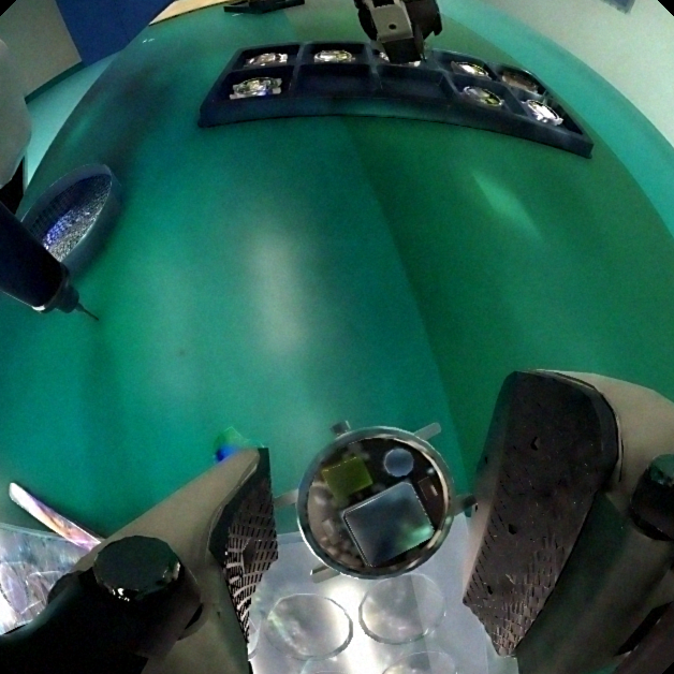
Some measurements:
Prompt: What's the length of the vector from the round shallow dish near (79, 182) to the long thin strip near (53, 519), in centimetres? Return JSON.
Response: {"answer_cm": 24.1}

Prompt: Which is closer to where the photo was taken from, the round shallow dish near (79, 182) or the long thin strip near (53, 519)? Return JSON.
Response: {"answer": "long thin strip"}

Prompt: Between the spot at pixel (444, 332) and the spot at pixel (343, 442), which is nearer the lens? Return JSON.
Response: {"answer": "spot at pixel (343, 442)"}

